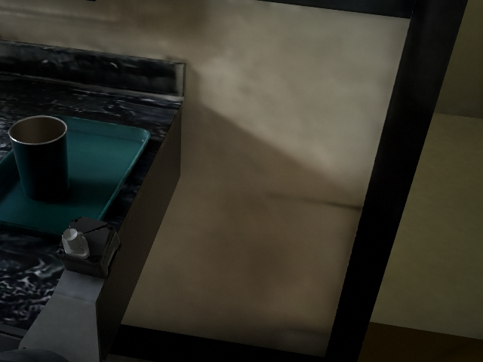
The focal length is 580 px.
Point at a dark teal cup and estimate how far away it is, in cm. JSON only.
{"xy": [47, 146], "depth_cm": 75.5}
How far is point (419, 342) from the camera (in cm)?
171.5
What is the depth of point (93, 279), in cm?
32.6
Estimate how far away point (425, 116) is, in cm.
106.1
